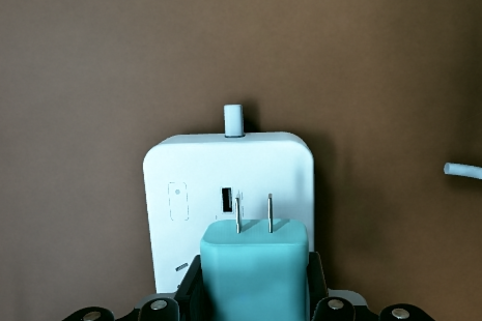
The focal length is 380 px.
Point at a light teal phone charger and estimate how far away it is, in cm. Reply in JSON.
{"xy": [272, 258], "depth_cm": 13.8}
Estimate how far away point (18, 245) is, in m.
0.227
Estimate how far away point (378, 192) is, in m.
0.222
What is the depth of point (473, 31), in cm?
20.3
